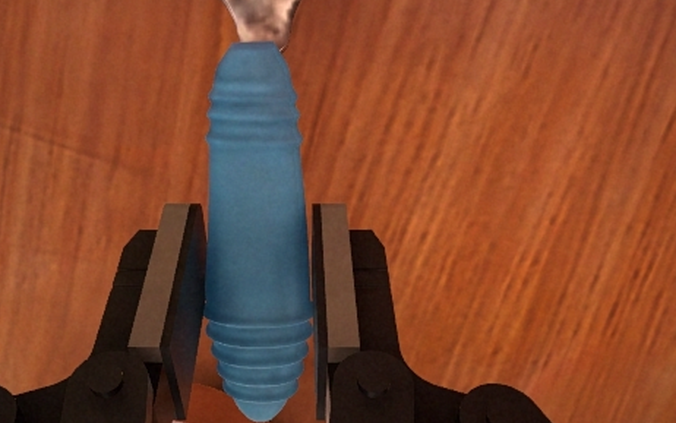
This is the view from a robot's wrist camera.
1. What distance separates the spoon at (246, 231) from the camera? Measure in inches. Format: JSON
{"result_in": 4.9}
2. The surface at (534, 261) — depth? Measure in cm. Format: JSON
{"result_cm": 19.8}
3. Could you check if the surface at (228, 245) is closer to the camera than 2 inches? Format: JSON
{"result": false}
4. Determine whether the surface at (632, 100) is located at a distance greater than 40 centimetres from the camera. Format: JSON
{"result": false}
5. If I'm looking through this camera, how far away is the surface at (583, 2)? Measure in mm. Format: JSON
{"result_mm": 175}
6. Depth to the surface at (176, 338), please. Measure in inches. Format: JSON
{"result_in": 4.2}
